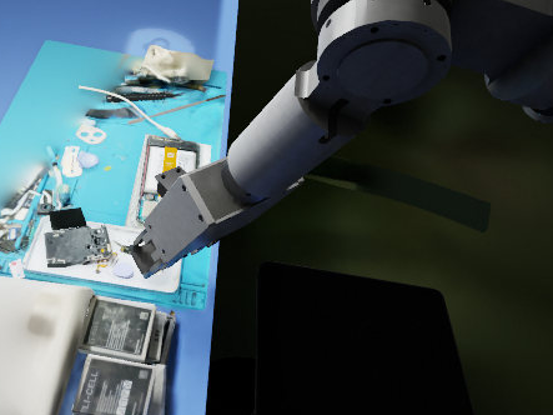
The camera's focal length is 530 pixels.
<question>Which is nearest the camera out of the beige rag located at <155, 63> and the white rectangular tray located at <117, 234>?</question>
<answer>the white rectangular tray</answer>
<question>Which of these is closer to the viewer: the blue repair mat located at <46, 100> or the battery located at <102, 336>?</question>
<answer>the battery</answer>
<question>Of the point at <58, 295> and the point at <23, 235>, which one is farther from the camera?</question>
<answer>the point at <23, 235></answer>
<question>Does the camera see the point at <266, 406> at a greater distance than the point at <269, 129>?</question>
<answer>yes</answer>
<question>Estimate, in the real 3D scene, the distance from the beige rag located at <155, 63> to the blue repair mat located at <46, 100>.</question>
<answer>about 172 mm</answer>
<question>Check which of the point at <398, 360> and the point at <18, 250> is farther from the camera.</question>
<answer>the point at <398, 360></answer>
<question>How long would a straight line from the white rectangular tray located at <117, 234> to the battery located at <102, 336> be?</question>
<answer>about 164 mm</answer>
